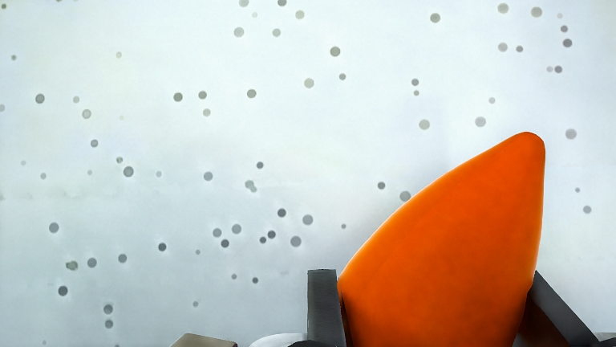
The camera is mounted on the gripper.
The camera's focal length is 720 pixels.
[request] What's the distance from my viewpoint to pixel (408, 332)? Answer in mm.
[reply] ~138mm
[request] I need to know if pixel (270, 346) is closer than 80mm to the camera.
[reply] No
[request] Could you estimate how far pixel (497, 280) is from the camera? Answer in mm.
[reply] ~143mm
